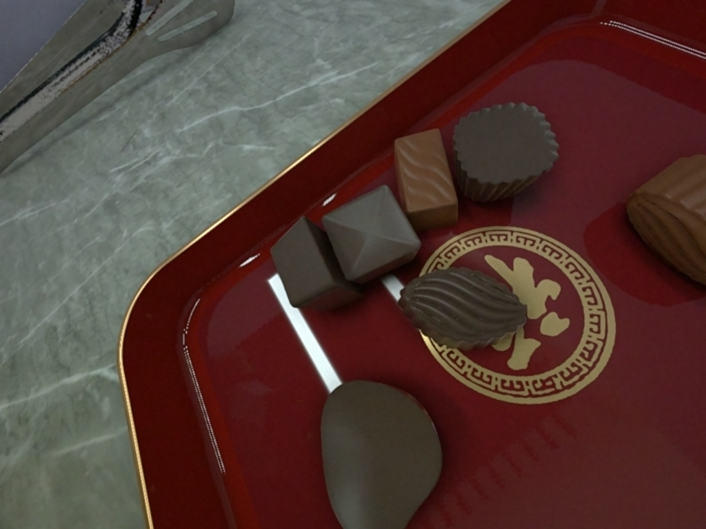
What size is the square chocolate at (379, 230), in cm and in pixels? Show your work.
Physical span ≈ 2.6 cm
Edge pixels: (335, 253), (406, 218)
Span in the image = √((406 − 335)² + (253 − 218)²) = 79 px
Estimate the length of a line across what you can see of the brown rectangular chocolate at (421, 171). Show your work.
Physical span ≈ 3.6 cm
Edge pixels: (412, 135), (435, 227)
Span in the image = √((435 − 412)² + (227 − 135)²) = 95 px
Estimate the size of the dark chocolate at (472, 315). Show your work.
Physical span ≈ 3.3 cm
Edge pixels: (414, 278), (508, 338)
Span in the image = √((508 − 414)² + (338 − 278)²) = 112 px
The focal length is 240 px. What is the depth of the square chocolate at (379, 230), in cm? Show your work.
Distance = focal length × physical span / span in the image = 240 × 2.6 / 79 = 7.9 cm
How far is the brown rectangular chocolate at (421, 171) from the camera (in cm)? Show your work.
Distance = focal length × physical span / span in the image = 240 × 3.6 / 95 = 9.1 cm
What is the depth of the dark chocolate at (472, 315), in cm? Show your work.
Distance = focal length × physical span / span in the image = 240 × 3.3 / 112 = 7.1 cm
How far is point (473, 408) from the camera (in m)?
0.072
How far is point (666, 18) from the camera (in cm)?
8.9
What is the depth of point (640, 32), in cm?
9.4
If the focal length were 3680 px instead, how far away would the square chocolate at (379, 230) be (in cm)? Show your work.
Distance = focal length × physical span / span in the image = 3680 × 2.6 / 79 = 121.1 cm
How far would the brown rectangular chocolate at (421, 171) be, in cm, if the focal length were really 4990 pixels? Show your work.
Distance = focal length × physical span / span in the image = 4990 × 3.6 / 95 = 189.1 cm
